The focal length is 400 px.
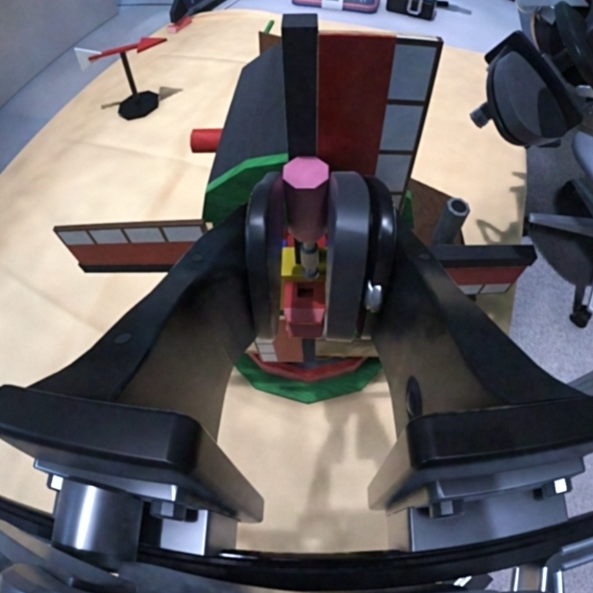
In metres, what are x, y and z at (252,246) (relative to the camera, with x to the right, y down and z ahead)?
(-0.008, -0.009, 0.073)

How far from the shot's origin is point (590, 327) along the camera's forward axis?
3.539ft

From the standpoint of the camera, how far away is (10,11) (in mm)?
462

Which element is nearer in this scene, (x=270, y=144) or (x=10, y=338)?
(x=270, y=144)

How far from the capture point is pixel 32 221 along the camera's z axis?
0.421 meters

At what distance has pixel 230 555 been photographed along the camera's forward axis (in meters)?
0.050

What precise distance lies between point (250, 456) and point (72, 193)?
1.252 ft

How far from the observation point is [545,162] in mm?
1435

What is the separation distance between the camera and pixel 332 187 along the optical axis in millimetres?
93

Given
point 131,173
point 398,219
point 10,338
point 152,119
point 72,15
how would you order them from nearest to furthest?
point 398,219 → point 10,338 → point 131,173 → point 152,119 → point 72,15

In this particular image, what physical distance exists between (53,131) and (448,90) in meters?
0.630

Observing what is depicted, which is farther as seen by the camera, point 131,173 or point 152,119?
point 152,119

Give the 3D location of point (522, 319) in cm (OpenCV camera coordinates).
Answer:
(70.8, 8.6, 110.8)

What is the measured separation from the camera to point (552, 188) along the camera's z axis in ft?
4.468

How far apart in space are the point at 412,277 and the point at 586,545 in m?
0.061

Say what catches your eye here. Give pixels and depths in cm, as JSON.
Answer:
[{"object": "weather vane", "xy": [145, 103], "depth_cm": 50.8}, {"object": "drill", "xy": [421, 5], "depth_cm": 62.7}]

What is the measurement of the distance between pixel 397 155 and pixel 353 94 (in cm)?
2.4

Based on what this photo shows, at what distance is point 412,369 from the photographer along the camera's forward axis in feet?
0.233
